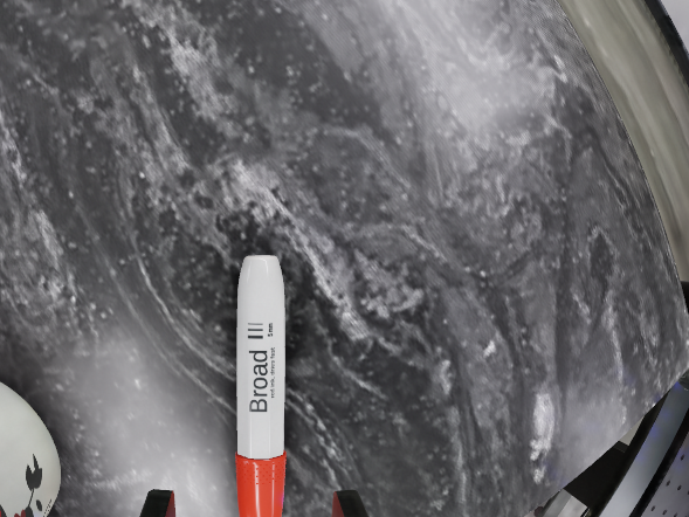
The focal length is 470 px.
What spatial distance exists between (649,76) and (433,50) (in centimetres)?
169.1

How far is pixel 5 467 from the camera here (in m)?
0.136

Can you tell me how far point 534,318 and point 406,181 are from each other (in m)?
0.098

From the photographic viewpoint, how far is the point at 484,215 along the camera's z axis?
0.727ft

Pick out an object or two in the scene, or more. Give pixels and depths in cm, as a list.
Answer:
- marker (255, 358): 18.9 cm

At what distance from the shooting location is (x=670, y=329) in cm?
25.5

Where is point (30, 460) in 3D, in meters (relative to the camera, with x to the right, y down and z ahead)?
(-0.124, 0.091, 0.156)

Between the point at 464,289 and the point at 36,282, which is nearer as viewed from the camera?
the point at 36,282

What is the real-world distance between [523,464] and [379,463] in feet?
0.279

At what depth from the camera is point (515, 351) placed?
23.0 cm

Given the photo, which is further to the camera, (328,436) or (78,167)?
(328,436)

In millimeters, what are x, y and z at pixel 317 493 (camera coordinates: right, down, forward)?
(-8, 115, 214)

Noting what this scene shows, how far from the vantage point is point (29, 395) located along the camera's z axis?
18.3cm

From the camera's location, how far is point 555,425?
0.239 metres

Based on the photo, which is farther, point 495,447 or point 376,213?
point 495,447

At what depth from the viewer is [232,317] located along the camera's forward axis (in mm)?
200

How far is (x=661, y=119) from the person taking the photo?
1419 millimetres

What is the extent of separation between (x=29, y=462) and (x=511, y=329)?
22.7cm
